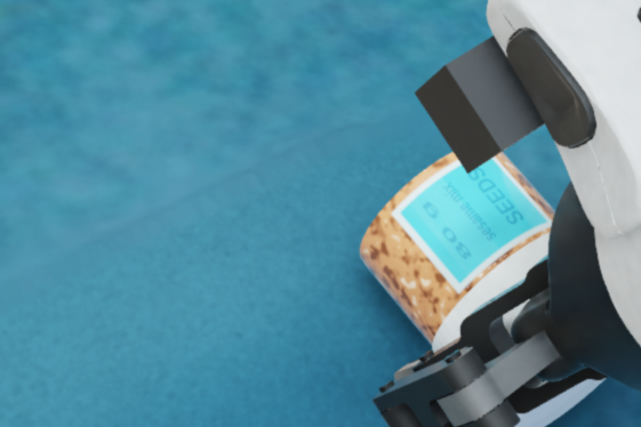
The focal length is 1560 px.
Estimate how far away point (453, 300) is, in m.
0.515
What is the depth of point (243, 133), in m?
0.592
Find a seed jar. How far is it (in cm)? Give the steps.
Position in the image: (474, 224)
Opposite edges: (388, 293), (518, 169)
Apparent size = sqrt((518 - 388)^2 + (293 - 169)^2) = 180 px
Actual size ≈ 6.2 cm
Distance from the camera = focal length * actual size / apparent size = 1560 * 6.2 / 180 = 53.7 cm
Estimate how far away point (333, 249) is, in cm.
57.4
